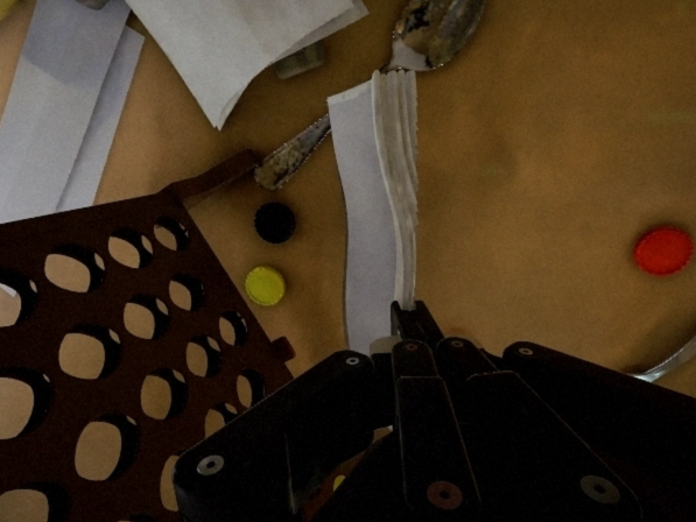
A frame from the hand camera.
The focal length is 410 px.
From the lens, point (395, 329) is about 6.1 inches away.
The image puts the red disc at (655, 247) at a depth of 10.4 inches.
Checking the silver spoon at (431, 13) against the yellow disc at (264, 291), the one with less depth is the silver spoon.
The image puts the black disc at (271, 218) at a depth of 12.2 inches.
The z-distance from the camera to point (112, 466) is 16.8 inches.
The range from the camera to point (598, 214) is 10.6 inches.
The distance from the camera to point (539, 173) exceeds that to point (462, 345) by 5.8 inches.
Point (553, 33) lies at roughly 9.7 inches from the camera.
